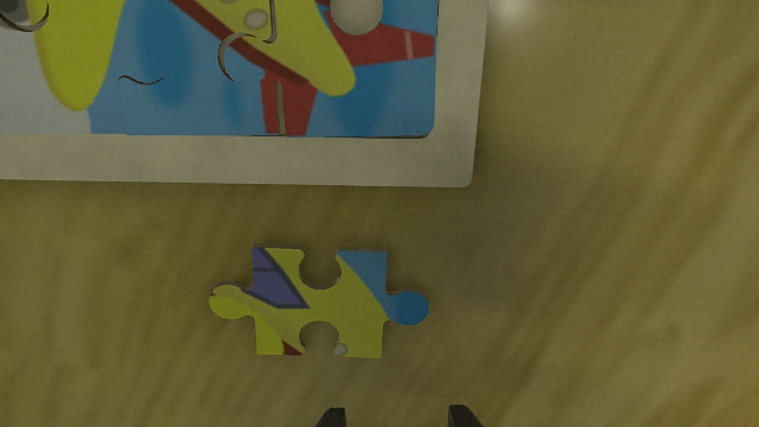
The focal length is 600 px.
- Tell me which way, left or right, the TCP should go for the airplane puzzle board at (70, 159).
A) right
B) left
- B
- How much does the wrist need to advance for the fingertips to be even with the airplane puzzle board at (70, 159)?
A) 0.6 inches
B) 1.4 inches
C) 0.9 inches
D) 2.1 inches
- B
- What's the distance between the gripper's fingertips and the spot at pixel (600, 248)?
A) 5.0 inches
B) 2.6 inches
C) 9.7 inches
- B
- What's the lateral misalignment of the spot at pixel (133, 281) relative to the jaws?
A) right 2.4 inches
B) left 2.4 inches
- B
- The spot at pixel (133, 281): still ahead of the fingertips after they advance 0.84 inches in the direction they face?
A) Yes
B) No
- A
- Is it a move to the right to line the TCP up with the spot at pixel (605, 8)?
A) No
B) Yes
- B
